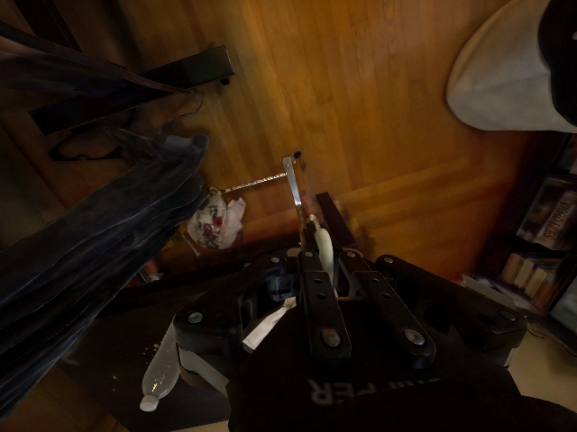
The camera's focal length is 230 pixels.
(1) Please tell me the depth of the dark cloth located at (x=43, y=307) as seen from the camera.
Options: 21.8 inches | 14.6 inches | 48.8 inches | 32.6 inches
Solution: 14.6 inches
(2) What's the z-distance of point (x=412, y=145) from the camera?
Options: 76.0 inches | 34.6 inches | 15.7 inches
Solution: 34.6 inches
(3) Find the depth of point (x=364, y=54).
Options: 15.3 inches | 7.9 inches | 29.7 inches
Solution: 29.7 inches
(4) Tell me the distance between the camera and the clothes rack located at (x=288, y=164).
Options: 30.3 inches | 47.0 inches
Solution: 30.3 inches
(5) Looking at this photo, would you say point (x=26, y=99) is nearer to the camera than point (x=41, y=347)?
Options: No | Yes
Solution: No
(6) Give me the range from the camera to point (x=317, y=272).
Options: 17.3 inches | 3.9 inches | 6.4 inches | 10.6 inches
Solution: 3.9 inches
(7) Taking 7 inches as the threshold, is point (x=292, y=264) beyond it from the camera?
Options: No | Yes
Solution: No
